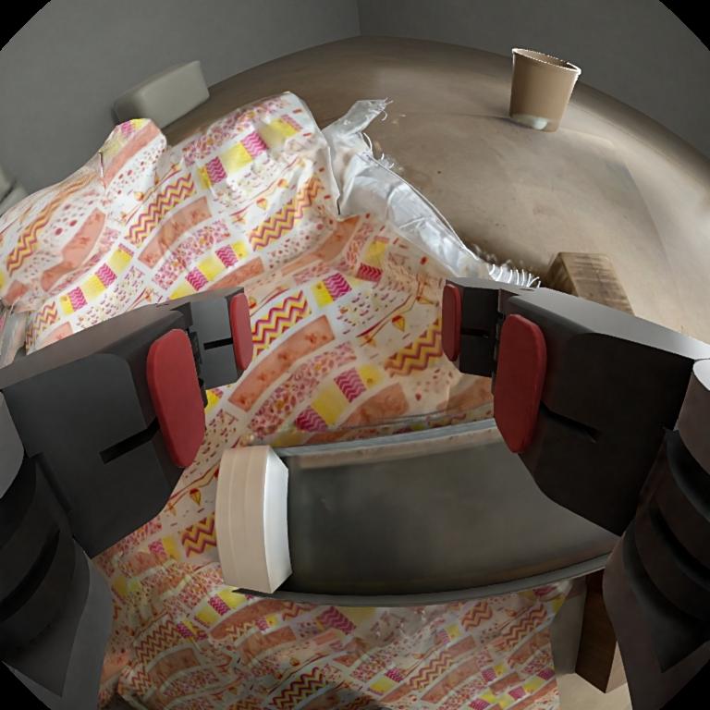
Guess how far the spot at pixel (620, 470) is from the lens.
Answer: Somewhere near 4.6 cm.
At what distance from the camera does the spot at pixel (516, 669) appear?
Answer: Roughly 23.4 cm.
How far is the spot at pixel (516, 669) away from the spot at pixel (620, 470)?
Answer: Best guess: 45.5 cm.
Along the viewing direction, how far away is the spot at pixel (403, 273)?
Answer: It's about 45.3 cm away.
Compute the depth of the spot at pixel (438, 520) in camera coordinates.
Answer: 32.0 cm, roughly.
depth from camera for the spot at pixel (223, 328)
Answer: I'd say 12.6 cm.
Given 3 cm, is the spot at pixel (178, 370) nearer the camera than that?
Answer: No.
